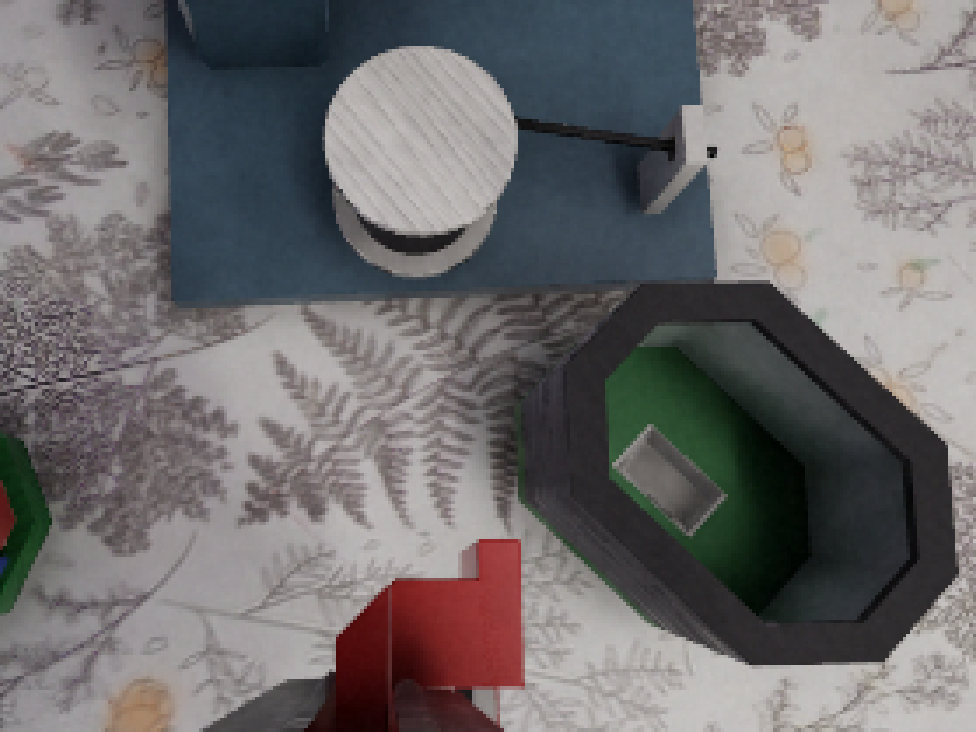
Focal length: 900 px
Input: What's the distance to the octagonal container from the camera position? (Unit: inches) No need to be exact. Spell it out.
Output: Ten inches.
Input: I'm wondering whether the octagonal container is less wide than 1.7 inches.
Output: No.
